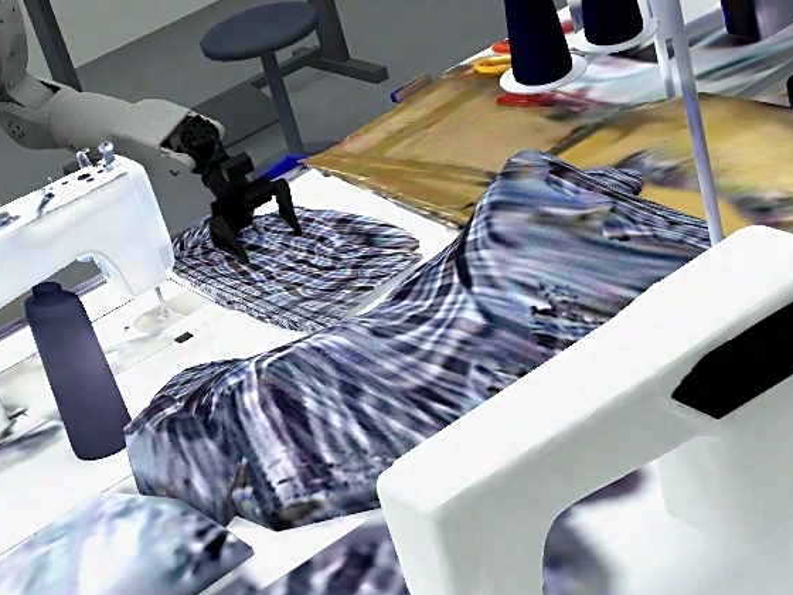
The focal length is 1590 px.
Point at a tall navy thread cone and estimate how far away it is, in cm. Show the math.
Pixel: (65, 349)
Endpoints: (48, 282), (109, 455)
Apparent size = sqrt((109 - 48)**2 + (455 - 282)**2) = 183 px
Real size ~ 23.5 cm
Distance from the camera = focal length * real size / apparent size = 1590 * 23.5 / 183 = 204.2 cm
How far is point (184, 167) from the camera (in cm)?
243.5
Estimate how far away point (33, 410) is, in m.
2.166
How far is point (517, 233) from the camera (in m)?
2.007
